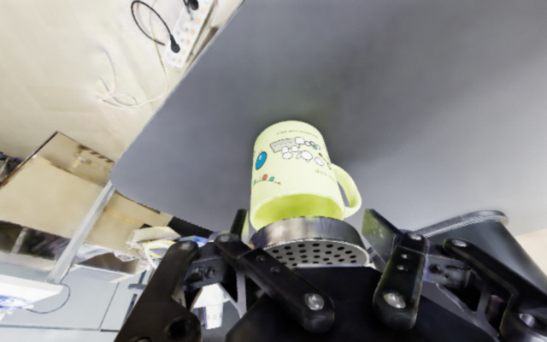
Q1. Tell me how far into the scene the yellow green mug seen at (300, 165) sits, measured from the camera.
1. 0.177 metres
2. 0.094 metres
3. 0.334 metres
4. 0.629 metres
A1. 1.

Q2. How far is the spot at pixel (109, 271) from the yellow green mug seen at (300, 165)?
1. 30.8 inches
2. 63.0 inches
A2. 2.

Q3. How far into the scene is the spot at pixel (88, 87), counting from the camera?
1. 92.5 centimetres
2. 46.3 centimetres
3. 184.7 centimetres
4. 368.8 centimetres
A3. 1.

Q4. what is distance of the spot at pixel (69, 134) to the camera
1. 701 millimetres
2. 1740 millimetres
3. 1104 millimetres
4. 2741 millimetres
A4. 3.

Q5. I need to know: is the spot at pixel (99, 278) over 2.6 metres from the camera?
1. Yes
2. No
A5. 2.

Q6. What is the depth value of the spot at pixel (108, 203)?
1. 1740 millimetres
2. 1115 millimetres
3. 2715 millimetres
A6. 2.

